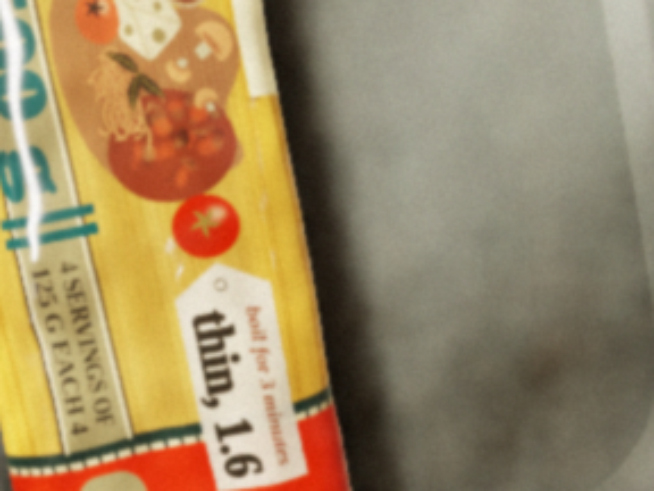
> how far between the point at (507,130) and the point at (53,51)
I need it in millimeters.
123 mm
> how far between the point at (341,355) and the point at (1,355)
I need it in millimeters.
89 mm
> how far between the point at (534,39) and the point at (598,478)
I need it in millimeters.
130 mm
